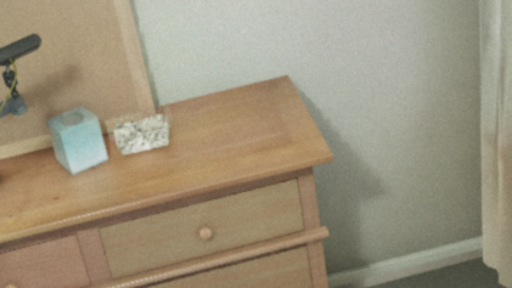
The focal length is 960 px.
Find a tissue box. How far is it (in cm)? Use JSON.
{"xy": [86, 144], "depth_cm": 259.5}
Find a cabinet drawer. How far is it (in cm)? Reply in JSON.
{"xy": [33, 275], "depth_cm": 257.1}
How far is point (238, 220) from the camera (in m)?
2.610
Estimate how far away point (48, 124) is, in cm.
262.7
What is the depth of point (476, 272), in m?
3.287
